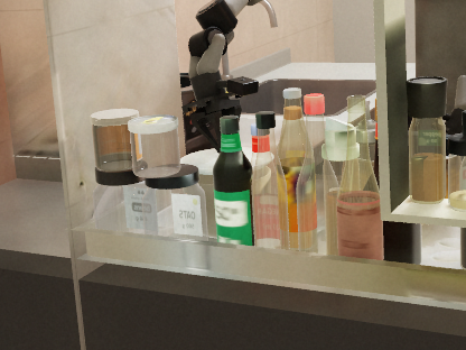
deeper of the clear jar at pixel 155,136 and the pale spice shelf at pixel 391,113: the clear jar
